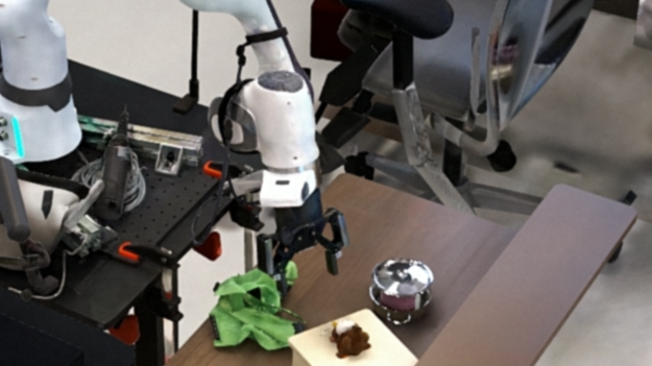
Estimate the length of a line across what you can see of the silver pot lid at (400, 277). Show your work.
Actual span ≈ 9.9 cm
Endpoints: (371, 277), (432, 277)
Apparent span = 432 − 371 = 61 px
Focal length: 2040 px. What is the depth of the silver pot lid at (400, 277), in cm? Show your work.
Distance = focal length × actual span / apparent span = 2040 × 9.9 / 61 = 331.1 cm
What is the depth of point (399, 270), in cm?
331.0
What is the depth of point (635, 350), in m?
4.29
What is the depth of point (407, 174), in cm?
457.8
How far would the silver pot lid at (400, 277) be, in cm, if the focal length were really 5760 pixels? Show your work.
Distance = focal length × actual span / apparent span = 5760 × 9.9 / 61 = 934.8 cm
